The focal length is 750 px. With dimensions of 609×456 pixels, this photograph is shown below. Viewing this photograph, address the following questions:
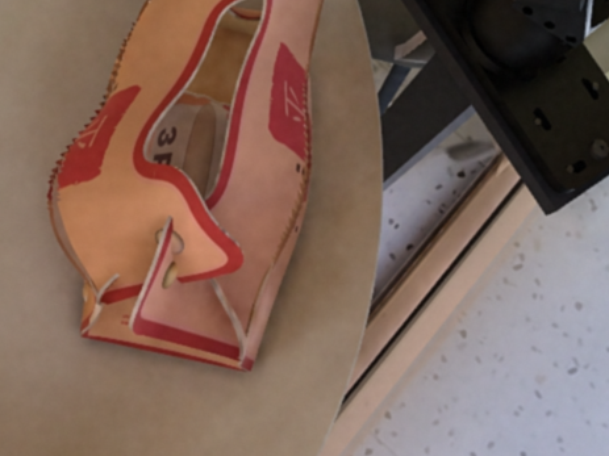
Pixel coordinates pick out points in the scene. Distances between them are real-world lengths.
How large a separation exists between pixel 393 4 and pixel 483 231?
51.6cm

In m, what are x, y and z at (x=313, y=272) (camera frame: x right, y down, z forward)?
(0.005, 0.025, 0.413)

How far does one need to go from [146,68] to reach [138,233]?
7.9 centimetres

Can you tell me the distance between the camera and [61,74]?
408 millimetres

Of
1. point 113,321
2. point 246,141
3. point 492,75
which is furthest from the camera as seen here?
point 492,75

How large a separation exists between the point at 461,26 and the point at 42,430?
0.318 metres

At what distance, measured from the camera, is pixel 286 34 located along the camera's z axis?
1.098ft

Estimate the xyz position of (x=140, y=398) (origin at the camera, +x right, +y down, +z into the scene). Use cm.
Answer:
(-8.3, 8.6, 38.0)

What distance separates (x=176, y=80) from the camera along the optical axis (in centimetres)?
29.8

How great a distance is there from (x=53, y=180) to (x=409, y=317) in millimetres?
870

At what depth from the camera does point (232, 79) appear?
425mm

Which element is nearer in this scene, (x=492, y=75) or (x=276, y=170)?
(x=276, y=170)

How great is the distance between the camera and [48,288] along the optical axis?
1.253 ft

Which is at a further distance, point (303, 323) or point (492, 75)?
point (492, 75)

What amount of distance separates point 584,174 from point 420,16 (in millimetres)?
136

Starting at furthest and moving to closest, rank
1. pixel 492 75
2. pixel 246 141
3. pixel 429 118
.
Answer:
1. pixel 429 118
2. pixel 492 75
3. pixel 246 141

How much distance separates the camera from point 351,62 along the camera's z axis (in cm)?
44.7

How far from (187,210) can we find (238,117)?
60 mm

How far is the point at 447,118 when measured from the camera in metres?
0.523

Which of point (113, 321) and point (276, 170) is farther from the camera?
point (113, 321)

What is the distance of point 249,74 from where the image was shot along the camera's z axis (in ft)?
1.009

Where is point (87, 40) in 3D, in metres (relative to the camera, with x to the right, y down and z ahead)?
(-0.120, -0.104, 0.415)

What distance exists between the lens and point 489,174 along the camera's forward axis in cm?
123.0
